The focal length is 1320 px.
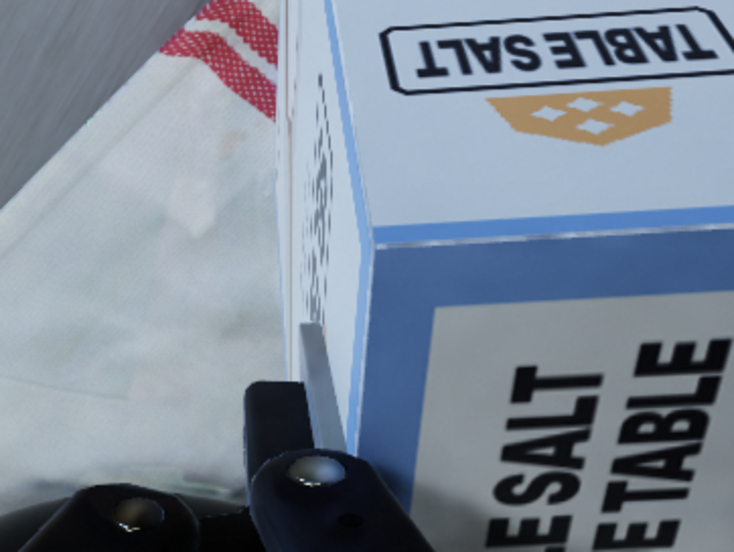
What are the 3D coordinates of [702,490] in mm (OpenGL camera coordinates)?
(32, -20, -131)

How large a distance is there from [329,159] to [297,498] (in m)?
0.05

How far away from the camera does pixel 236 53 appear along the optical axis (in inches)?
14.58

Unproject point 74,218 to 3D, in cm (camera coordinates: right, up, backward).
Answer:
(-9.0, 1.8, -39.8)

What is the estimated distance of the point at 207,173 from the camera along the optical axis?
0.39 m

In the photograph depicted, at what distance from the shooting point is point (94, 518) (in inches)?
4.46

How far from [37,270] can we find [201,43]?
9.6 centimetres

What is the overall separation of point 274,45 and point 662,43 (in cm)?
24.1

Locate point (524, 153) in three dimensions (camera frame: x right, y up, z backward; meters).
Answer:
(0.014, 0.011, -0.123)

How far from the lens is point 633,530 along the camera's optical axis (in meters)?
0.13

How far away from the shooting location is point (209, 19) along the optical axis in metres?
0.36

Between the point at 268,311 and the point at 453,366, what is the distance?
0.31 m

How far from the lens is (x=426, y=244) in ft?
0.37

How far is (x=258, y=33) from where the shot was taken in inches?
14.46

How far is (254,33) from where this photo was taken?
1.205 ft

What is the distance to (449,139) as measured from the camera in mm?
125

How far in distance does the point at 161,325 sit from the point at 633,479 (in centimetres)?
31.0

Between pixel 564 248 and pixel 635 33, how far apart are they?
3.9 cm
